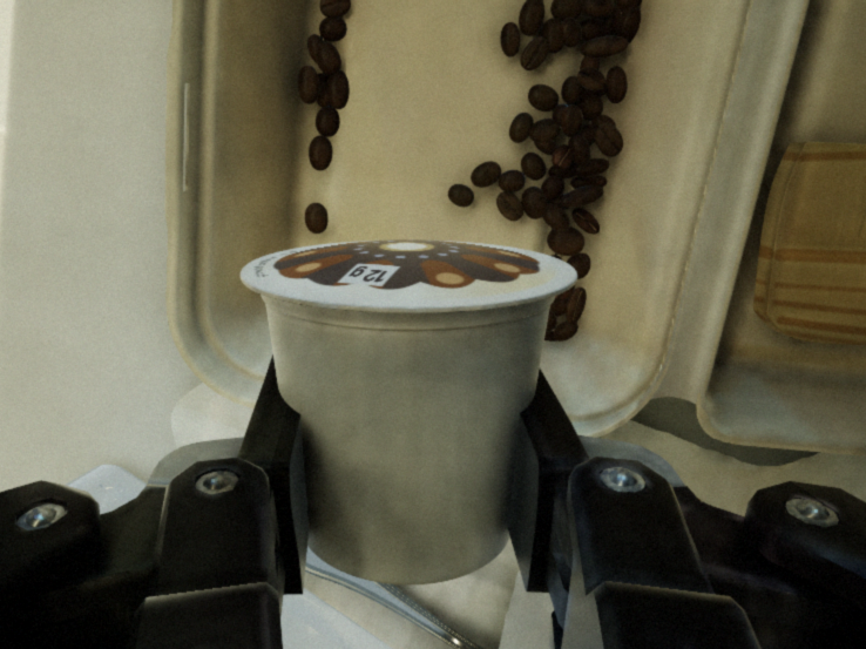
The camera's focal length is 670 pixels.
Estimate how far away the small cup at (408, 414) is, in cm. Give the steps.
Physical span: about 5.1 cm
Endpoints: (408, 239), (408, 584)
Apparent span = 584 - 239 = 345 px
Depth = focal length * physical span / apparent span = 670 * 5.1 / 345 = 9.9 cm
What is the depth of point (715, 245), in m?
0.197
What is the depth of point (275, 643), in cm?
5.0
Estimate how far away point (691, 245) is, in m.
0.196
